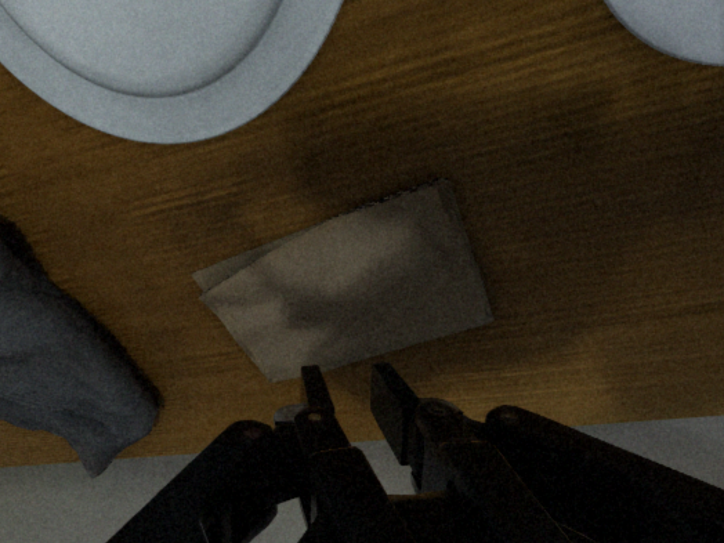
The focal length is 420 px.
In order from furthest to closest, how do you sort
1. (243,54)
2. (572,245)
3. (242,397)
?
1. (242,397)
2. (572,245)
3. (243,54)

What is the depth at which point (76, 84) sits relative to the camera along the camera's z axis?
0.188 metres

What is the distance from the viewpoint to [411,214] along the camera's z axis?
243 millimetres

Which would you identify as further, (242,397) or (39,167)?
(242,397)

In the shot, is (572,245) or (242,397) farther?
(242,397)

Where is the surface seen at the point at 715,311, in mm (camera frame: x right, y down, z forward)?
(195, 30, 308)

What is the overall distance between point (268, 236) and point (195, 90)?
0.087m

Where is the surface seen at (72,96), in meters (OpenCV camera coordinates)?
(-0.149, -0.086, 0.191)

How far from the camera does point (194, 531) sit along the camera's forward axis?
0.232 feet

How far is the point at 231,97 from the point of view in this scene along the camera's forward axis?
0.203m

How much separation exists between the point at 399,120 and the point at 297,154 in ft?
0.171

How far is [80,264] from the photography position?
244mm

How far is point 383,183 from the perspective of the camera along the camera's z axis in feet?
0.784

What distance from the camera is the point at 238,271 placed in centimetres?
25.8

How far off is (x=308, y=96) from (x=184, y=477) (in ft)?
0.592

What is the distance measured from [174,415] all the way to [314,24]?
30.8 cm

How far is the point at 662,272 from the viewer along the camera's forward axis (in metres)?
0.288
